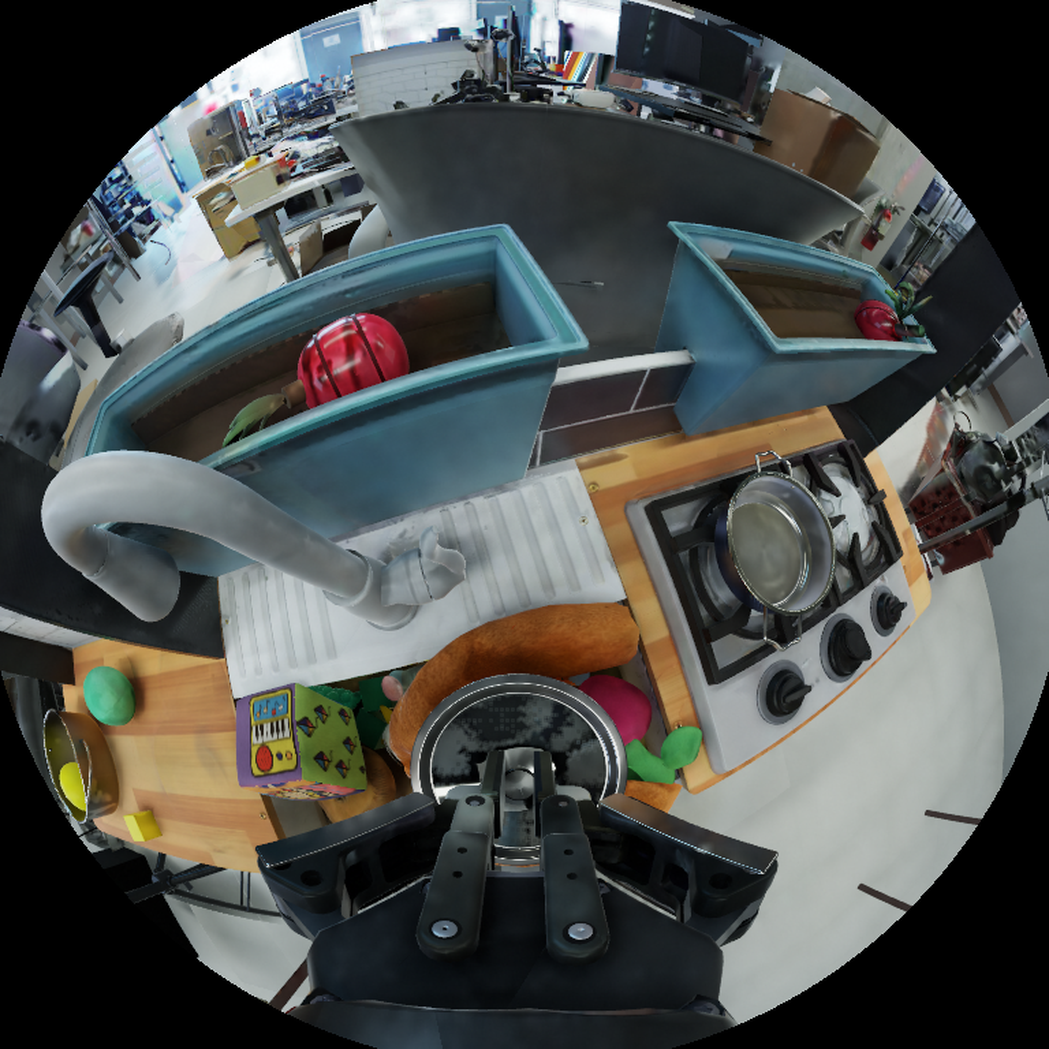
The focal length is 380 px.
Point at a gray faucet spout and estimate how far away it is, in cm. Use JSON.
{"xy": [314, 563], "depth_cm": 13.1}
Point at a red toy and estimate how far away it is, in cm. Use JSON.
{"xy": [325, 357], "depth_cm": 12.1}
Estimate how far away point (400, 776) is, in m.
0.28
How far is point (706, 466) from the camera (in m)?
0.29
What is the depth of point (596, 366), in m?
0.20
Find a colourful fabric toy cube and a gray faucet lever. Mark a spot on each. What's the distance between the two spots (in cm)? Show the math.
Colourful fabric toy cube: at (294, 732), depth ≈ 19.4 cm
Gray faucet lever: at (448, 566), depth ≈ 19.2 cm
Difference in the image plane ≈ 16.7 cm
Depth difference = 19.4 − 19.2 = 0.2 cm
Distance = √(difference in the image plane² + depth difference²) = √(16.7² + 0.2²) = 16.7 cm
